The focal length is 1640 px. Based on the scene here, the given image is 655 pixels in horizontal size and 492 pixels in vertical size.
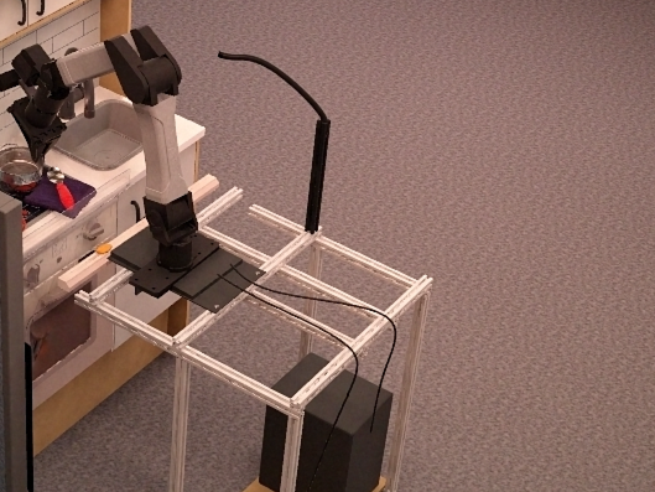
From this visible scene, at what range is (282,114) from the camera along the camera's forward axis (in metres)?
4.789

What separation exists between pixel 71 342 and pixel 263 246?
3.142 ft

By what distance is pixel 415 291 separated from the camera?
3.120 meters

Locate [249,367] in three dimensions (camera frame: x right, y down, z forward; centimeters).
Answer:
(-18.4, 28.7, 387.8)

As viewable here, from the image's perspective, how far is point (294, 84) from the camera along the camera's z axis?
305.5 cm

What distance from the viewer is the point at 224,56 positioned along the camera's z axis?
9.938 ft

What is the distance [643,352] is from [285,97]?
139.7cm

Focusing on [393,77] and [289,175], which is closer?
[289,175]

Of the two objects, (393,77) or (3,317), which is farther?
(393,77)

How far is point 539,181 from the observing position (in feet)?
15.213

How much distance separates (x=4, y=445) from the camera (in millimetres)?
3080

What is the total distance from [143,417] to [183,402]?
71.1cm

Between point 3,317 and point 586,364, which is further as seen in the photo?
point 586,364

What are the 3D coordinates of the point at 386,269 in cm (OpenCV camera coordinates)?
(11.6, 4.6, 320.8)

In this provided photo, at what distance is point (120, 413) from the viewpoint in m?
3.709

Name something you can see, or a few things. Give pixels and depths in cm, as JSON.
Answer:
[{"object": "silver metal pot", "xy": [21, 162], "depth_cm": 327.2}, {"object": "purple towel", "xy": [50, 191], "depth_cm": 324.5}]

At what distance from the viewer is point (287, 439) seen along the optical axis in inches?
114.03

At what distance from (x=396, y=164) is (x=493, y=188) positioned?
281 millimetres
